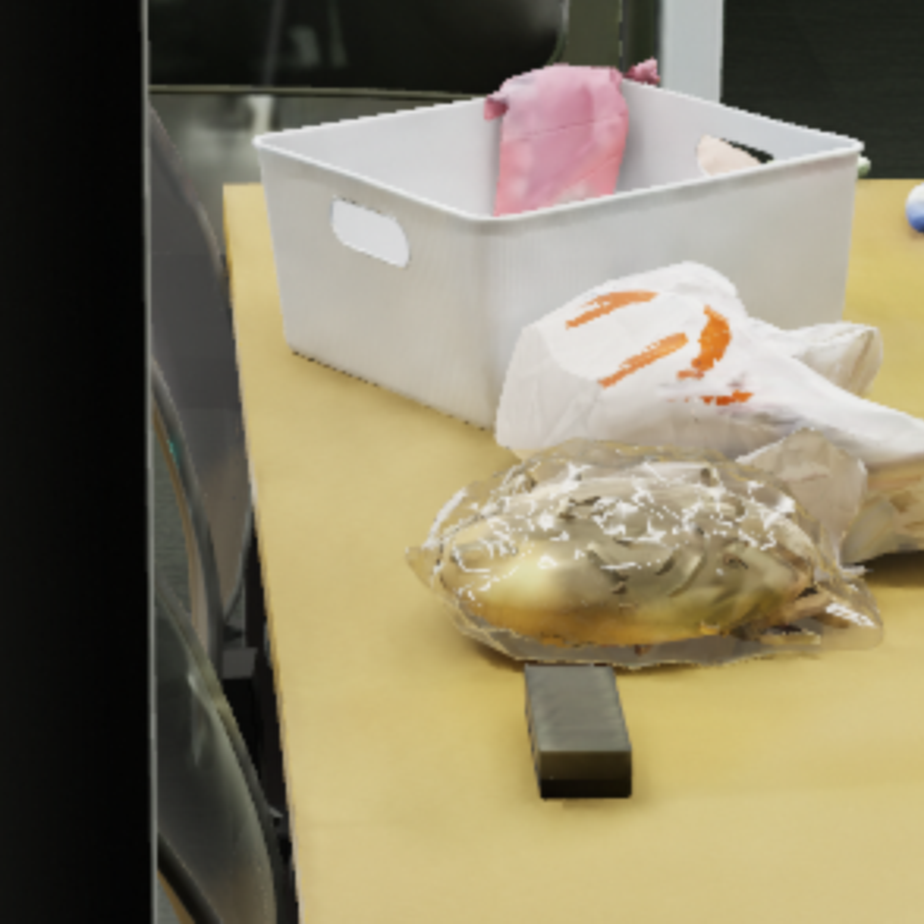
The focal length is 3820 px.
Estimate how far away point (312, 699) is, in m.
2.17
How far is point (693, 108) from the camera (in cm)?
295.4
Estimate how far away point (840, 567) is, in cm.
237.2
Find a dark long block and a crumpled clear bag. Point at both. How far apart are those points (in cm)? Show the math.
Dark long block: pixel (579, 705), depth ≈ 209.2 cm
Crumpled clear bag: pixel (598, 557), depth ≈ 219.2 cm
Gap across the image ≈ 7.5 cm
Depth gap = 219.2 - 209.2 = 10.0 cm
Straight-line distance = √(gap across the image² + depth gap²) = √(7.5² + 10.0²) = 12.5 cm
